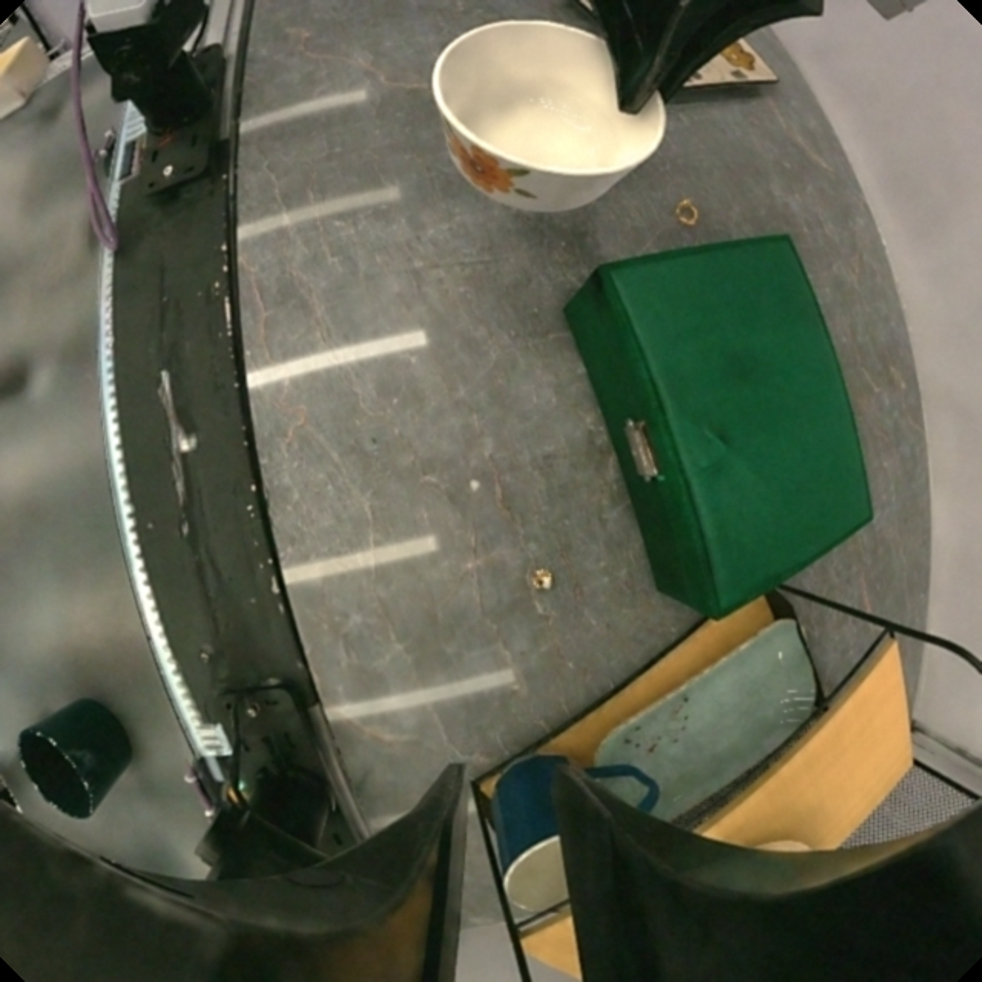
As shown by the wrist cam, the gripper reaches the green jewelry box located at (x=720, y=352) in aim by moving up.
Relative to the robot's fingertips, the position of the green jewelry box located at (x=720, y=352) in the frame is higher.
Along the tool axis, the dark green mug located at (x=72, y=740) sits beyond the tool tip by 6 cm.
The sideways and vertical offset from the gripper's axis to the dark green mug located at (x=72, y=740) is 33 cm to the left and 16 cm down.
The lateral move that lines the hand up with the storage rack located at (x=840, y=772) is 21 cm to the right.
